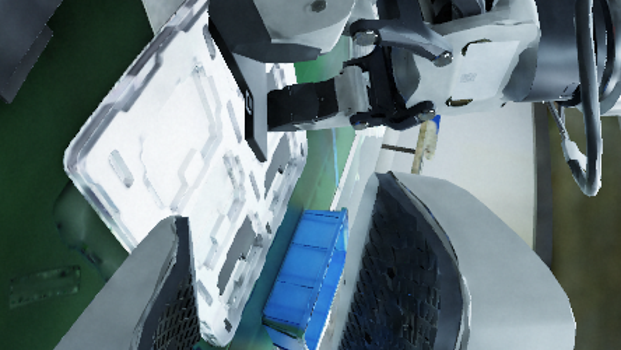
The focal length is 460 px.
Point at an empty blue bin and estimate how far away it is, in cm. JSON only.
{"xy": [323, 251], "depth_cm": 63.2}
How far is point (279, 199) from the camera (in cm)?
54.5
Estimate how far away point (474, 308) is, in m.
0.045
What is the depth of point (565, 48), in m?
0.146
